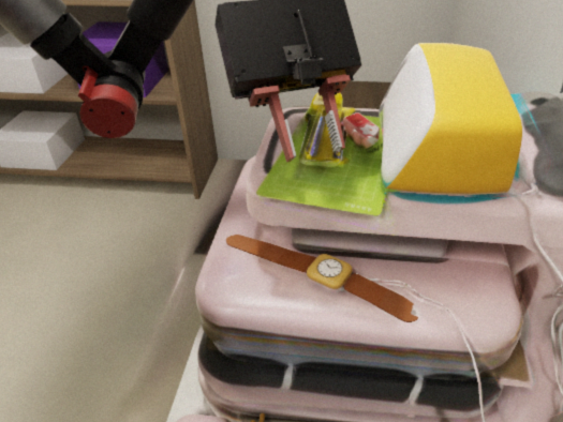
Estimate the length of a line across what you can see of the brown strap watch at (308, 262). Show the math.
True size ≈ 22.9 cm
Edge pixels: (247, 236), (412, 308)
Apparent size = √((412 - 247)² + (308 - 236)²) = 180 px
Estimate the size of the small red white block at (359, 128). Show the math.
True size ≈ 5.2 cm
Edge pixels: (347, 116), (375, 143)
Apparent size = √((375 - 347)² + (143 - 116)²) = 39 px
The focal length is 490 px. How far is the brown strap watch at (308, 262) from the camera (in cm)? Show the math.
Distance from the camera = focal length × true size / apparent size = 490 × 22.9 / 180 = 62.3 cm
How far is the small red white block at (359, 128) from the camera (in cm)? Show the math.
Distance from the camera = focal length × true size / apparent size = 490 × 5.2 / 39 = 65.3 cm
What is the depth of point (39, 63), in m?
1.946
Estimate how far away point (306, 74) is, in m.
0.483
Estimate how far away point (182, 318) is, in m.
1.658
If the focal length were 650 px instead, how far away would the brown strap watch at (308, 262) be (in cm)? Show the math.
Distance from the camera = focal length × true size / apparent size = 650 × 22.9 / 180 = 82.7 cm
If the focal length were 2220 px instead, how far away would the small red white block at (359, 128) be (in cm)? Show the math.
Distance from the camera = focal length × true size / apparent size = 2220 × 5.2 / 39 = 296.0 cm
